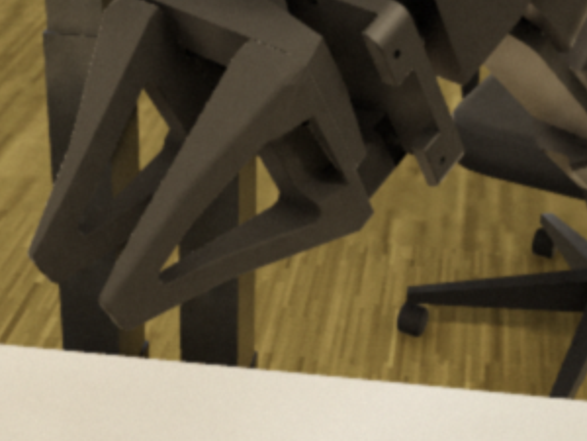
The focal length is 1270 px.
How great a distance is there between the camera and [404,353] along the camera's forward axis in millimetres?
2108

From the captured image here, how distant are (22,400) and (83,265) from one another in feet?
0.977

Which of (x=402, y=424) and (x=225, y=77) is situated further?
(x=402, y=424)

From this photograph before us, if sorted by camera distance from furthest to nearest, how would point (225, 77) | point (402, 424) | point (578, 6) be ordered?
1. point (402, 424)
2. point (578, 6)
3. point (225, 77)

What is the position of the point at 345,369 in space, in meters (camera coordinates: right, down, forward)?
(0.084, 0.239, 2.069)

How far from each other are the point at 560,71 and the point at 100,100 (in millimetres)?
182

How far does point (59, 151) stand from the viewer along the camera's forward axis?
93.4cm

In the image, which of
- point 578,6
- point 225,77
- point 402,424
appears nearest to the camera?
point 225,77

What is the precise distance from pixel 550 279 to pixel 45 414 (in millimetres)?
1519

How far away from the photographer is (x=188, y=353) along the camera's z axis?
1.004 meters

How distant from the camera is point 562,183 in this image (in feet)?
5.723

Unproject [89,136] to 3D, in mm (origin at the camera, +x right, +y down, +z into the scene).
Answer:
(-56, -23, 354)

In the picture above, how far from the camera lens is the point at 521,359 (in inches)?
82.58

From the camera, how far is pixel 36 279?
2290 millimetres

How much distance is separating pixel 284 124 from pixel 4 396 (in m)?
0.365

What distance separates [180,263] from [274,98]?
0.056m

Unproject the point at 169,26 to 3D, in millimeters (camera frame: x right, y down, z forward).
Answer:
(-35, -55, 361)

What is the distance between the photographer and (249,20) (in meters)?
0.341

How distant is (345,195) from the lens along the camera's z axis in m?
0.356

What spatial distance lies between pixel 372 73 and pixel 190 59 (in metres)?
0.056

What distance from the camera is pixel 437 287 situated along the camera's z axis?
2.109 meters

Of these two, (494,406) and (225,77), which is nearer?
(225,77)
